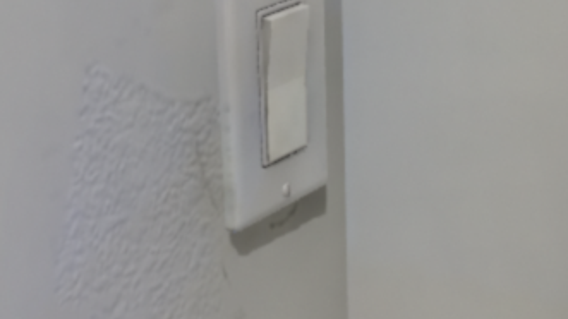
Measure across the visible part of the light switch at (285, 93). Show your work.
Physical size ≈ 6.2 cm
Endpoints: (285, 9), (285, 153)
Size in pixels = 153 - 9 = 144 px
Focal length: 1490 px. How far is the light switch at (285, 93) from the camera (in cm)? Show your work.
Depth = focal length × physical size / size in pixels = 1490 × 6.2 / 144 = 64.2 cm
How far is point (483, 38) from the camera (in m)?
0.62
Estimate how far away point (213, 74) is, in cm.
58.4
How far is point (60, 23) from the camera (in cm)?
50.7
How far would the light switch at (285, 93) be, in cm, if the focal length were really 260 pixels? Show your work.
Depth = focal length × physical size / size in pixels = 260 × 6.2 / 144 = 11.2 cm
